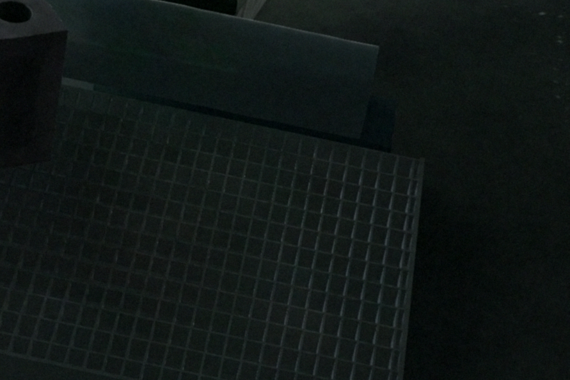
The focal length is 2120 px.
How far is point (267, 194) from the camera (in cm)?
403.4
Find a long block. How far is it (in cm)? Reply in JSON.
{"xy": [382, 129], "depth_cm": 421.4}
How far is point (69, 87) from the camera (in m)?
4.178
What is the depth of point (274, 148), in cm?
419.3
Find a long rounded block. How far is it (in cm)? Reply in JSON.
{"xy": [206, 44], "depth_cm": 412.5}
